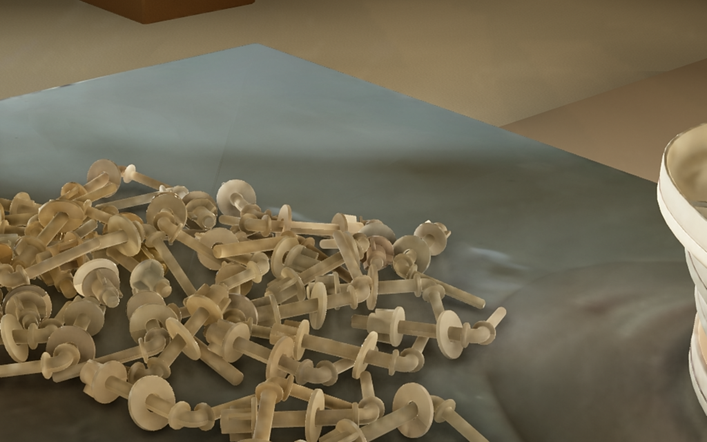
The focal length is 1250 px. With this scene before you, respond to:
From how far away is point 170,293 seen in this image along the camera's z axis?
30.76 inches

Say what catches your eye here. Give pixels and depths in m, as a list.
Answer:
- beige plastic hardware (268, 313): 0.749 m

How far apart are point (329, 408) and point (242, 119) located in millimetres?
483

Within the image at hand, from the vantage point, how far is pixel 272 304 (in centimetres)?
74.9

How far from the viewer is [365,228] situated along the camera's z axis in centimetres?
84.8

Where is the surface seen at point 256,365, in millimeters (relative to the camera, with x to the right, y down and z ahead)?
(-56, 84, 724)

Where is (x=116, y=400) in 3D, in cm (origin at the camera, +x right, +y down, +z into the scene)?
(-13.0, 9.9, 68.5)

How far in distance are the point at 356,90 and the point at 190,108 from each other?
16.5 cm

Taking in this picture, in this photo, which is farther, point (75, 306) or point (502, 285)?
point (502, 285)

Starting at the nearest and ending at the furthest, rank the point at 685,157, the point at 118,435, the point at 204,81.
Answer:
the point at 118,435 → the point at 685,157 → the point at 204,81

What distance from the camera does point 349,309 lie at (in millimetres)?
790

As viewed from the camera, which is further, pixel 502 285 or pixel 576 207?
pixel 576 207

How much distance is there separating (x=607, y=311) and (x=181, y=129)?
0.436m

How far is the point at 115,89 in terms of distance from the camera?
1165 mm

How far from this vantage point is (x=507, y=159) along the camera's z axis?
1.040m

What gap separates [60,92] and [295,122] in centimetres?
22.7

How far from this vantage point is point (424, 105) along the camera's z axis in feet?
3.798

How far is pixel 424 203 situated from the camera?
3.114 ft
